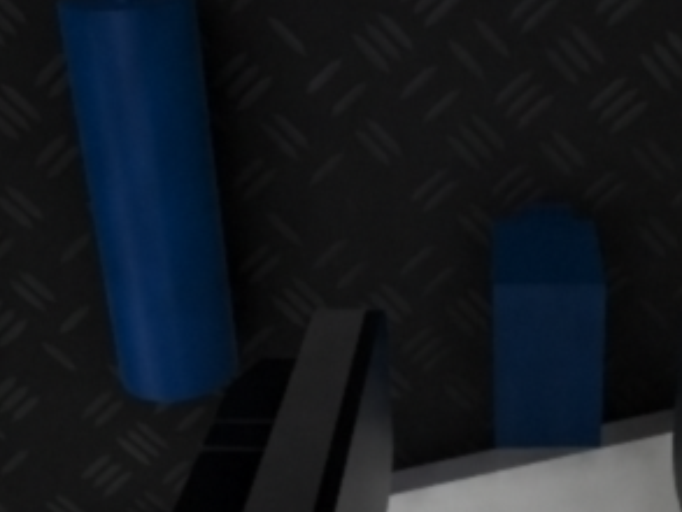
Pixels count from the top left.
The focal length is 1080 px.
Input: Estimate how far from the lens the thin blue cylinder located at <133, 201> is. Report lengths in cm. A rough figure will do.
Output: around 13 centimeters
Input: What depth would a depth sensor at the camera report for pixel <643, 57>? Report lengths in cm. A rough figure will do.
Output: around 13 centimeters
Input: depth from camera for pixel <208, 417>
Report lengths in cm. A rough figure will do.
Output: around 16 centimeters
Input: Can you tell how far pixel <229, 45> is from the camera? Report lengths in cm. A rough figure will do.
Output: around 13 centimeters
